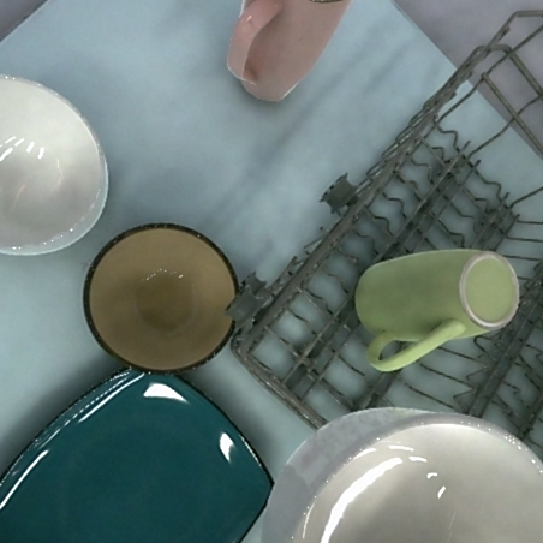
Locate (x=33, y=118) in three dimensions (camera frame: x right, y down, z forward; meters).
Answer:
(-0.184, -0.113, 0.232)

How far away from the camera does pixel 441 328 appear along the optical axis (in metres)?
0.240

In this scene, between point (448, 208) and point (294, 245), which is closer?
point (294, 245)

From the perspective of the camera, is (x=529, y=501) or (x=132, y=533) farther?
(x=132, y=533)

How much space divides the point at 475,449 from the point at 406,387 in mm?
238

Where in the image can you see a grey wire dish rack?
[249,291]

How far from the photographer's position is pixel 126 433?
0.228 m

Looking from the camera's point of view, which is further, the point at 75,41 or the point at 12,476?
the point at 75,41

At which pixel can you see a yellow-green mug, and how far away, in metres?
(481, 292), 0.241 metres

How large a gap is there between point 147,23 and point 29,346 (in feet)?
1.055

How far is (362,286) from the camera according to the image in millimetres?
315

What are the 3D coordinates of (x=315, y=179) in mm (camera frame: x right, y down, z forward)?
(42, -92, 351)

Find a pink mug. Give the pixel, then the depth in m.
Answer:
(294,18), 0.252 m

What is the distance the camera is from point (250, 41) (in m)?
0.240

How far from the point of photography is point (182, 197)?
29.6 centimetres

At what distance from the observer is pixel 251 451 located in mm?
246

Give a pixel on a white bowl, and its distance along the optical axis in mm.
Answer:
[0,130], 228 mm

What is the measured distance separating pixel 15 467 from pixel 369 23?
1.869ft

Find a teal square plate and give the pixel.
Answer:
(151, 459)

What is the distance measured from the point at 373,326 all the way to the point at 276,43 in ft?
0.834

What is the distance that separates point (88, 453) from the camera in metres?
0.214

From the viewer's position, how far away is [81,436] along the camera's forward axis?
21.4 cm

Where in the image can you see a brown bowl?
(136, 309)
